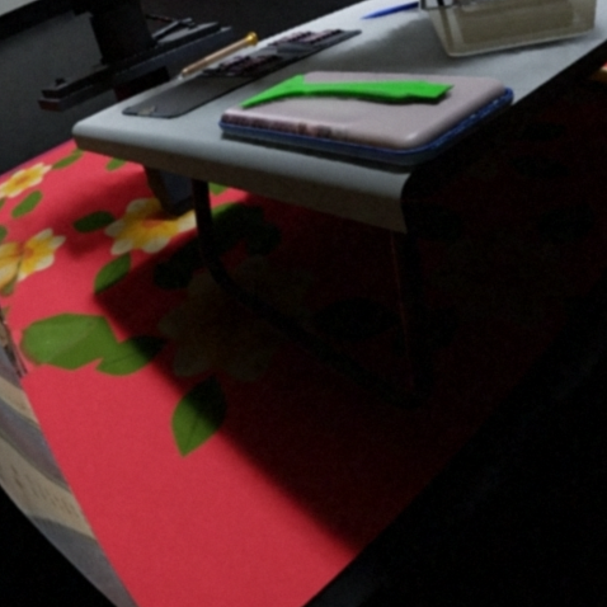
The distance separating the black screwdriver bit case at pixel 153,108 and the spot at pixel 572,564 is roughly 17.1 in.
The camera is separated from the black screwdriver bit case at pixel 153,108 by 17.0 in.
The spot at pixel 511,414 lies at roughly 16.7 in from the camera.
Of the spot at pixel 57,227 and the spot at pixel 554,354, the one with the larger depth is the spot at pixel 57,227.
